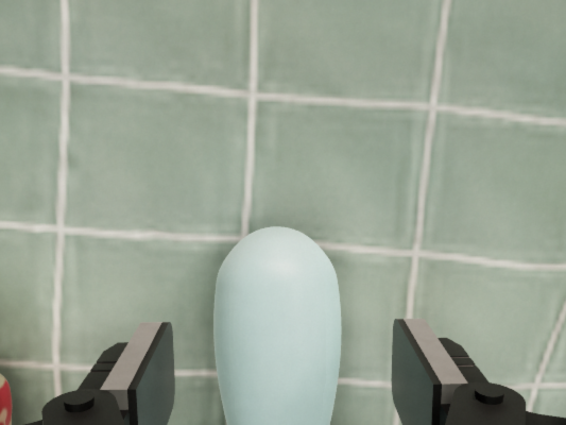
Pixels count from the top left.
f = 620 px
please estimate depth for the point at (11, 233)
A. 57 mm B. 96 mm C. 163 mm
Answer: C
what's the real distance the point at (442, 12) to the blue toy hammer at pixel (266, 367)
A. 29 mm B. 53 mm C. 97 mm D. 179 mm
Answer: C
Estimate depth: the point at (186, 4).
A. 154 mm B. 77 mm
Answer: A
